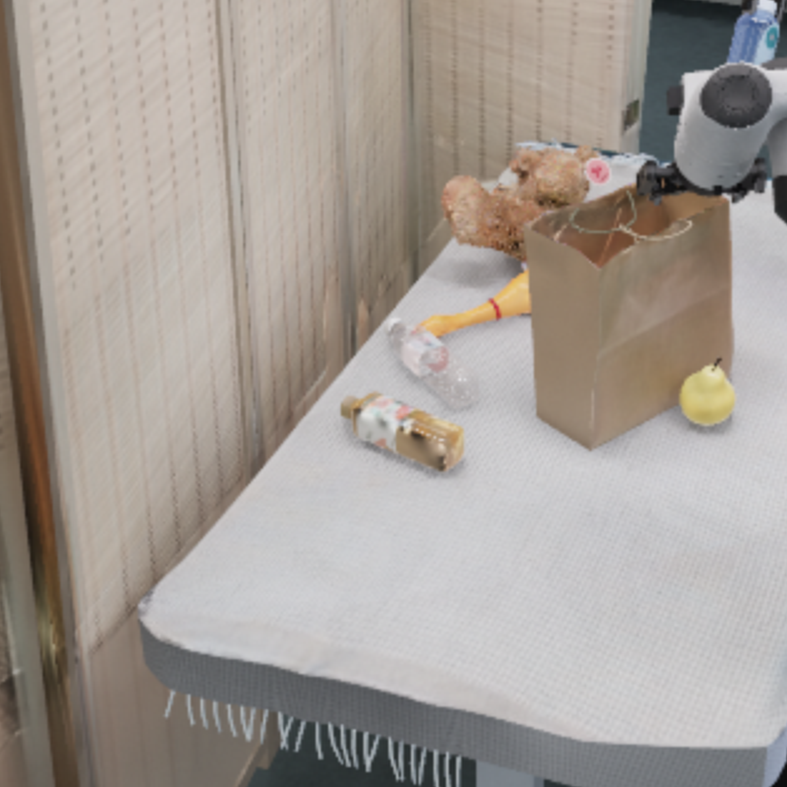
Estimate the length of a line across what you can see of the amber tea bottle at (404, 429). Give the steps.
Real size ≈ 16.3 cm
Opposite edges: (351, 407), (463, 454)
Size in the image = √((463 − 351)² + (454 − 407)²) = 121 px
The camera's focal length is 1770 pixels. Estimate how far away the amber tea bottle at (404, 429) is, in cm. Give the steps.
Distance = focal length × real size / size in the image = 1770 × 16.3 / 121 = 238.4 cm
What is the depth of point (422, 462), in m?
2.286
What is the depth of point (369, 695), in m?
1.939
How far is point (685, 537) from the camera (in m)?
2.181
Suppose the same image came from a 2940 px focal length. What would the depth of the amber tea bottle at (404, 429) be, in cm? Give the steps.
Distance = focal length × real size / size in the image = 2940 × 16.3 / 121 = 396.0 cm
